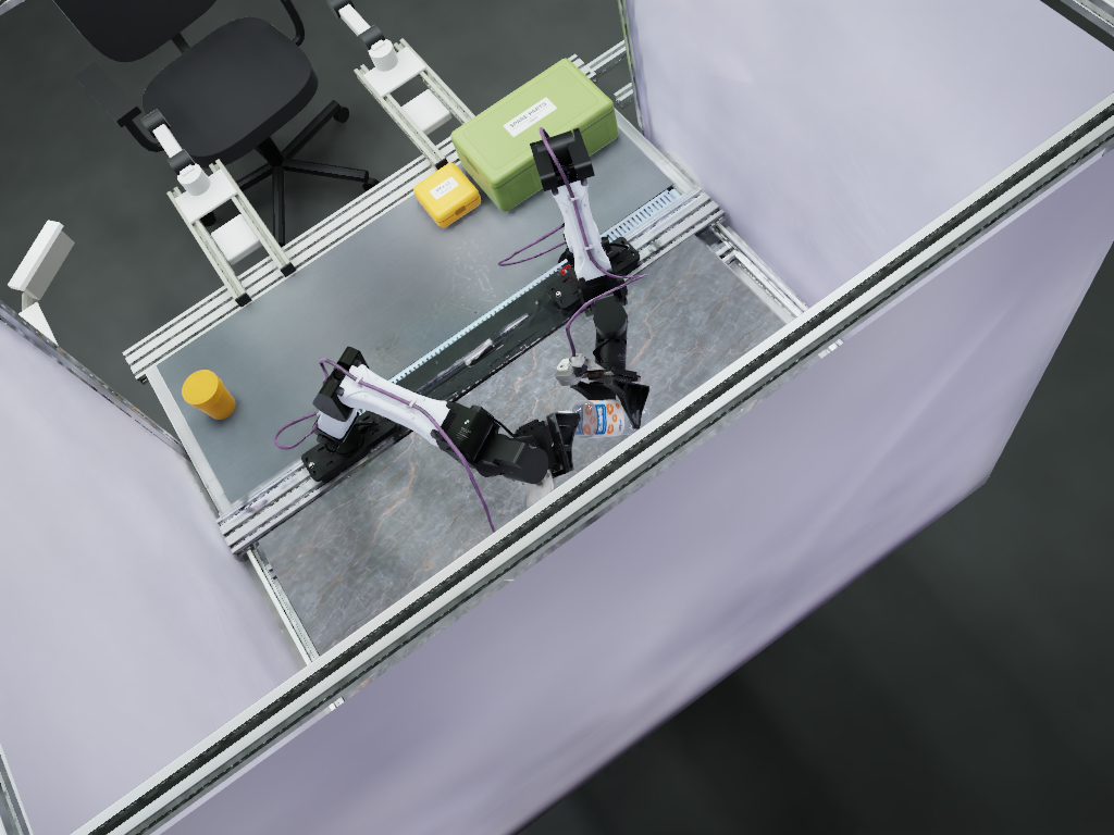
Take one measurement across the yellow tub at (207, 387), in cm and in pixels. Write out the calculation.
Physical size ≈ 11.7 cm
Edges: (189, 376), (228, 416)
Apparent size = √((228 − 189)² + (416 − 376)²) = 56 px
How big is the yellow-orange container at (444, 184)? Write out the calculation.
Physical size ≈ 11.7 cm
Edges: (425, 209), (469, 180)
Apparent size = √((469 − 425)² + (209 − 180)²) = 53 px
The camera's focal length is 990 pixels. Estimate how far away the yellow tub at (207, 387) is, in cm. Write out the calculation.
Distance from the camera = focal length × physical size / apparent size = 990 × 11.7 / 56 = 206.8 cm
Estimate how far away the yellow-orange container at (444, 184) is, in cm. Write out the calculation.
Distance from the camera = focal length × physical size / apparent size = 990 × 11.7 / 53 = 218.5 cm
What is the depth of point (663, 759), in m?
2.369
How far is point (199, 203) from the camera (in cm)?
233.4
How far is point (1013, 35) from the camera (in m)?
1.070
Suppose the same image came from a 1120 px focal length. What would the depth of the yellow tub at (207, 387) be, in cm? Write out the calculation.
Distance from the camera = focal length × physical size / apparent size = 1120 × 11.7 / 56 = 234.0 cm
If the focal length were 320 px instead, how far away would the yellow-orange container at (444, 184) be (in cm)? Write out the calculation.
Distance from the camera = focal length × physical size / apparent size = 320 × 11.7 / 53 = 70.6 cm
